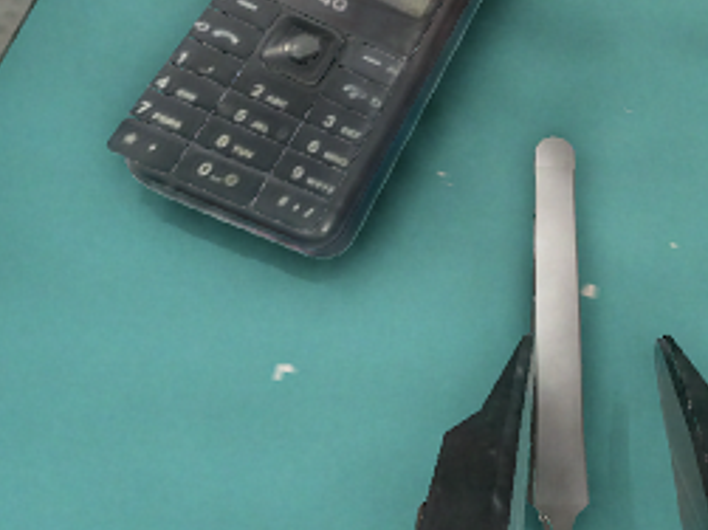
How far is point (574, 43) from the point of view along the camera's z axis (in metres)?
0.151

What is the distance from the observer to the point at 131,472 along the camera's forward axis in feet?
0.515

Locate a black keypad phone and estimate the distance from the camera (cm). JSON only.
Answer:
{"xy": [337, 85], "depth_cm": 14.6}

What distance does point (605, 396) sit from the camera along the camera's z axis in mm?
135

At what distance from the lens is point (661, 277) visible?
0.135 metres

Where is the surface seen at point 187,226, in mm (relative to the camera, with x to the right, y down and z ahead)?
(-35, -12, 164)

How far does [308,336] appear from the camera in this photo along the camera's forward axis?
0.504 ft

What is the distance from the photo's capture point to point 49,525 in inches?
6.24

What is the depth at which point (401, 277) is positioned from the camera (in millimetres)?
151

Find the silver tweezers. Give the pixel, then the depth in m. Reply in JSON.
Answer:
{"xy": [559, 429], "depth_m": 0.124}

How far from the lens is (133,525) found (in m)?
0.155

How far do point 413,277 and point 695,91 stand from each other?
4.29 inches

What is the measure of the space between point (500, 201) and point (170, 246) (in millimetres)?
84

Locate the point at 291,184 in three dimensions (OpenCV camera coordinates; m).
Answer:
(-0.010, -0.021, 0.144)
